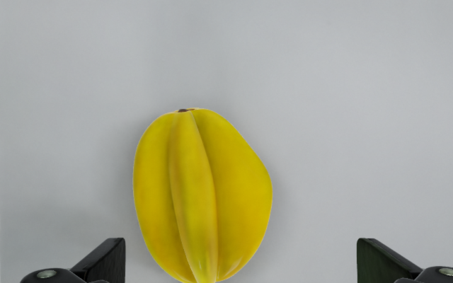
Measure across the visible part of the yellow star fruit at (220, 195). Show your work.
Physical span ≈ 7.6 cm
Opposite edges: (133, 195), (272, 195)
Span in pixels = 272 - 133 = 139 px
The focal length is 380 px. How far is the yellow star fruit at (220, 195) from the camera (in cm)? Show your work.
Distance = focal length · physical span / span in pixels = 380 · 7.6 / 139 = 20.8 cm
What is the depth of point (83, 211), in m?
0.25
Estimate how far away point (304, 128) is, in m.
0.26
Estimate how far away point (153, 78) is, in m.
0.25
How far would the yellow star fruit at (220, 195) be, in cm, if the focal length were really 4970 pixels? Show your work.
Distance = focal length · physical span / span in pixels = 4970 · 7.6 / 139 = 271.7 cm
